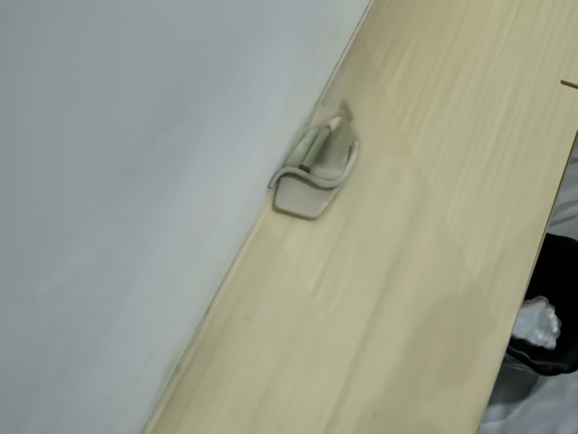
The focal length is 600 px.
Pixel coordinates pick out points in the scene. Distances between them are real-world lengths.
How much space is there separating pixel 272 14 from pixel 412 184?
435mm

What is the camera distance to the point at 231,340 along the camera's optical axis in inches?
36.21

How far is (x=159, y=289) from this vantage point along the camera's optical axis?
2.308ft

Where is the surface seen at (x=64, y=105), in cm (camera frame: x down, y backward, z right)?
(-7.4, -39.7, -15.0)

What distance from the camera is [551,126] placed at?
1.055 meters

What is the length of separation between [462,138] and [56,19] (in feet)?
2.703

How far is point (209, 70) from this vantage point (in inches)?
23.35

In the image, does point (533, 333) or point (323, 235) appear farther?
point (533, 333)

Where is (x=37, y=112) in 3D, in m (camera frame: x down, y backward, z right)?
(-0.065, -0.374, -0.158)

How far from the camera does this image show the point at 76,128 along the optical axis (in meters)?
0.420

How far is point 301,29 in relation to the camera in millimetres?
827

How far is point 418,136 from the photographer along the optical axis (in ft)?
3.460

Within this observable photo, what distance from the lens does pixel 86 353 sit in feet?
1.909

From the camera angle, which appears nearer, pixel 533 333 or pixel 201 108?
pixel 201 108

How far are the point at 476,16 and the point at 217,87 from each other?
2.400ft

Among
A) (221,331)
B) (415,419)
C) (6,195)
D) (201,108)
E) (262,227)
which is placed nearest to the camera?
(6,195)

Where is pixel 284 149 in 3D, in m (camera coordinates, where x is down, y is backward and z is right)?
(-0.114, -1.006, -0.007)

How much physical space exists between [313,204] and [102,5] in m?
0.634

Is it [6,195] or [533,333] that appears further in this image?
[533,333]

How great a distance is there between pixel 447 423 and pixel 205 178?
19.81 inches

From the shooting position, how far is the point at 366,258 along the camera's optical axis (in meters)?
0.967

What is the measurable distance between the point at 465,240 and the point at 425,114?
0.813 ft

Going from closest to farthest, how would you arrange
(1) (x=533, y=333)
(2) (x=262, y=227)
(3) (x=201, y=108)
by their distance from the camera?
1. (3) (x=201, y=108)
2. (2) (x=262, y=227)
3. (1) (x=533, y=333)
